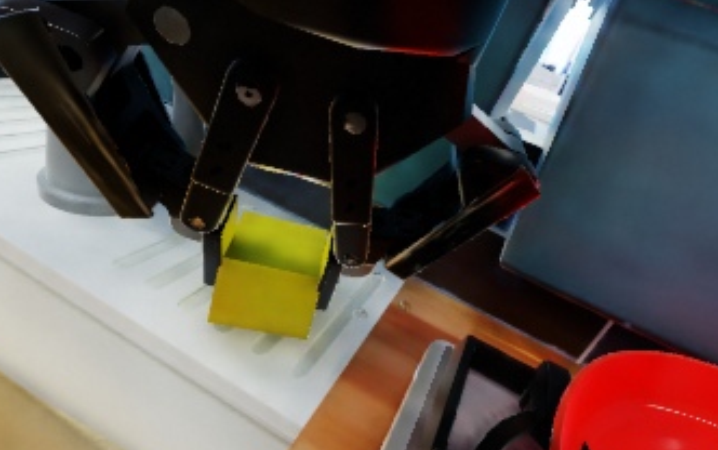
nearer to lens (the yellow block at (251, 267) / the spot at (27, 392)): yellow block at (251, 267)
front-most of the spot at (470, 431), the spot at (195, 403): spot at (470, 431)
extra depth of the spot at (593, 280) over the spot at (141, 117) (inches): 1.0
